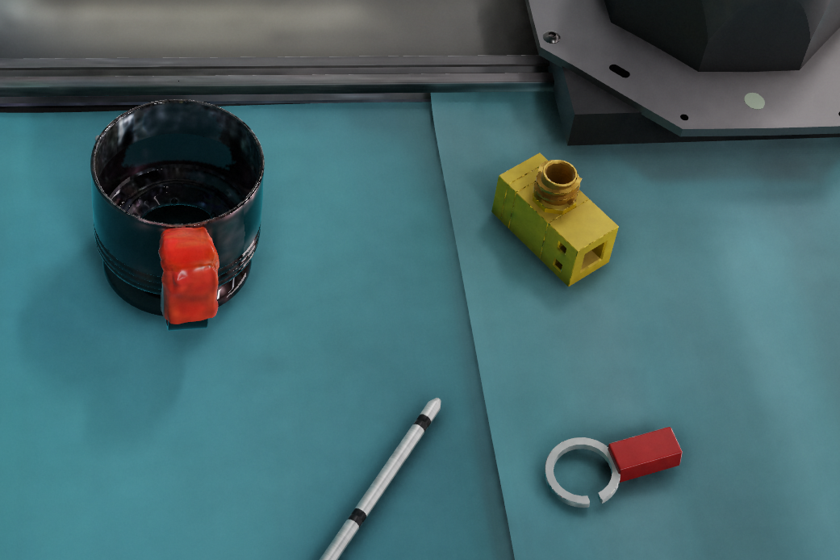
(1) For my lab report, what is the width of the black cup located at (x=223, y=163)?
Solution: ~7 centimetres
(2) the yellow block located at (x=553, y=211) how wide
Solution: ~4 centimetres
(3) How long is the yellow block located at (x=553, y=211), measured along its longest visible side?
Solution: ~6 centimetres
